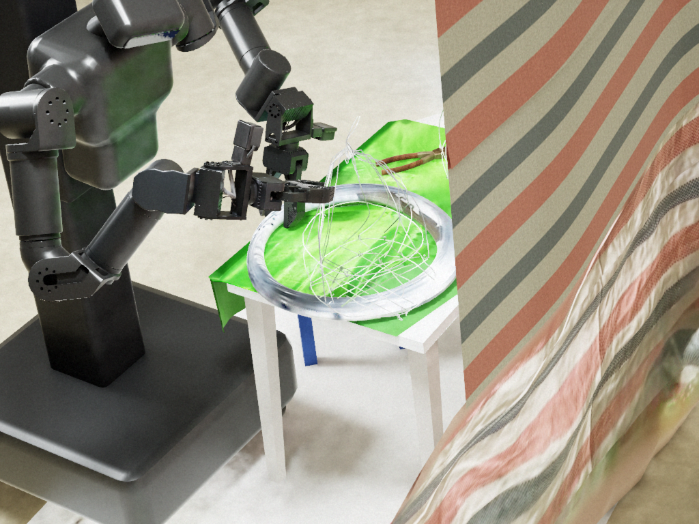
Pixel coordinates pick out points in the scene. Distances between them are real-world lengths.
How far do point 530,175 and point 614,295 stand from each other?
0.649 meters

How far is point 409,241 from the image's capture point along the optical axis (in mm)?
3687

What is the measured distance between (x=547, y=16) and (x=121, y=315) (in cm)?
144.7

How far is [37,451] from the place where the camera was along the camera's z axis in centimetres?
374.3

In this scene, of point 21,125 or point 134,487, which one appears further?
point 134,487

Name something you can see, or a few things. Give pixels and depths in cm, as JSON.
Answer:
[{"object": "brown pliers", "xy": [433, 154], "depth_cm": 393.2}, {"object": "blue stool", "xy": [303, 321], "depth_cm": 420.5}]

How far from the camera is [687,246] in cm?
365.3

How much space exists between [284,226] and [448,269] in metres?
0.410

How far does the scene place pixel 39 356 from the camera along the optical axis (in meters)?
3.981

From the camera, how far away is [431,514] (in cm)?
299.7

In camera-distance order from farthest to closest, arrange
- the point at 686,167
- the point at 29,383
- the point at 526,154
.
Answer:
the point at 29,383
the point at 686,167
the point at 526,154

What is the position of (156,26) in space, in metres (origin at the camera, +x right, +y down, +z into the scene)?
(-0.349, -0.427, 3.255)

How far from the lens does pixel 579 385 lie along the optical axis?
331.5cm

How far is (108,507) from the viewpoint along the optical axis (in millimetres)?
3686

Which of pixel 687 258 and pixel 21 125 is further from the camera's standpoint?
pixel 687 258

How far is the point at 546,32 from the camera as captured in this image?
2743 millimetres

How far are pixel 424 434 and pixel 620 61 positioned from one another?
919 mm

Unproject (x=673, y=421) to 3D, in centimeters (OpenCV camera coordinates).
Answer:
(69.7, 34.4, 386.7)
